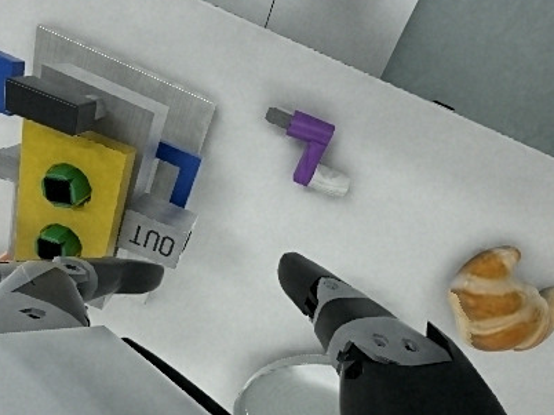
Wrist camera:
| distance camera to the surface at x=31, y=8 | 0.254 m |
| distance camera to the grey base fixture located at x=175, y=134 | 0.276 m |
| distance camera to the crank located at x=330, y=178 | 0.281 m |
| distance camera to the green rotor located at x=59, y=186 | 0.194 m |
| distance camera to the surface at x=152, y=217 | 0.213 m |
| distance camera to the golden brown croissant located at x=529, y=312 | 0.297 m |
